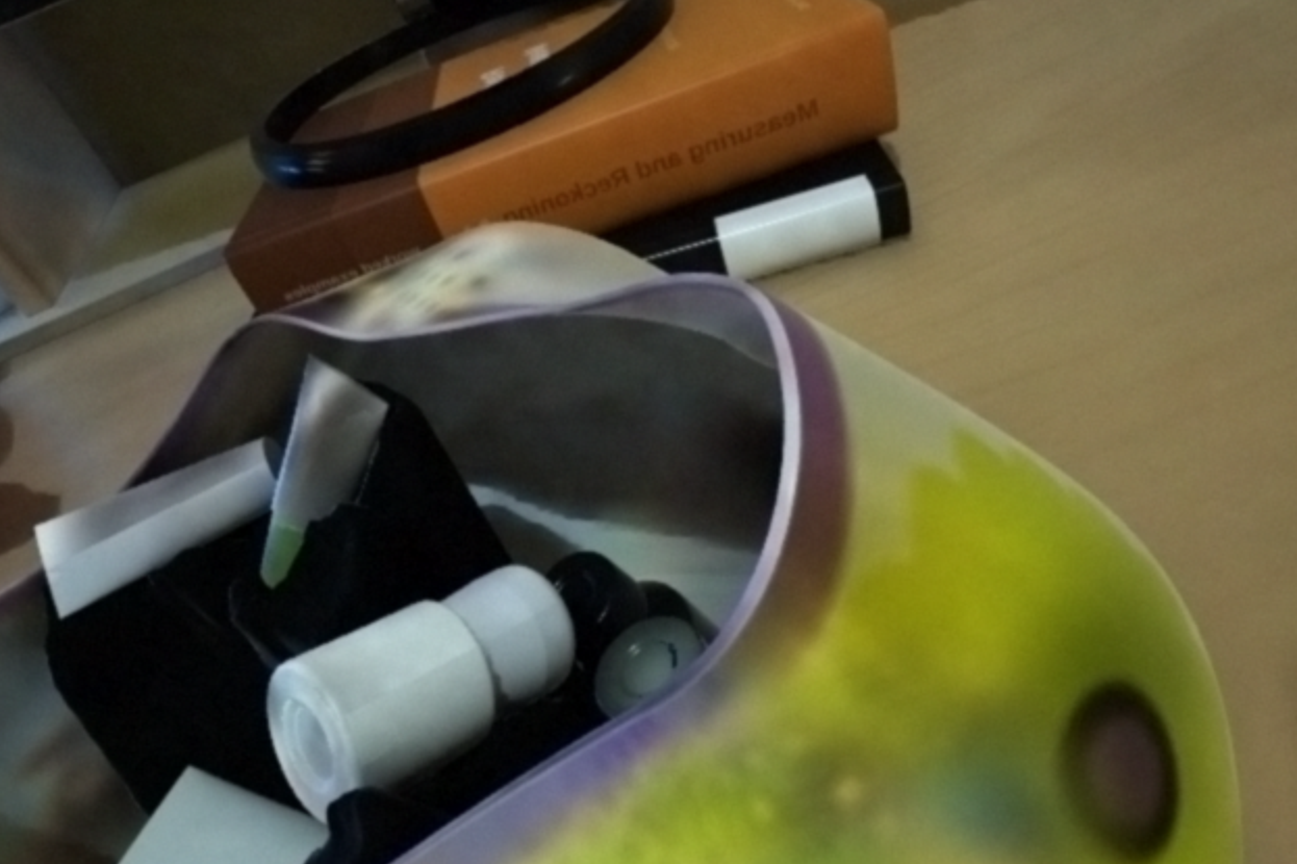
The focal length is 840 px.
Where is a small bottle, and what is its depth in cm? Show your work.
Location: (398, 683)
Edge pixels: (277, 757), (572, 624)
Apparent size = √((572 − 277)² + (757 − 624)²) = 324 px
Real size ≈ 4.3 cm
Distance = focal length × real size / apparent size = 840 × 4.3 / 324 = 11.1 cm
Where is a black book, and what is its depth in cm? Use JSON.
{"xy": [819, 221], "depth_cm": 28.5}
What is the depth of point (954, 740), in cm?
6.7
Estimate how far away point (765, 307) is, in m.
0.07
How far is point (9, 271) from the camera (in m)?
0.49
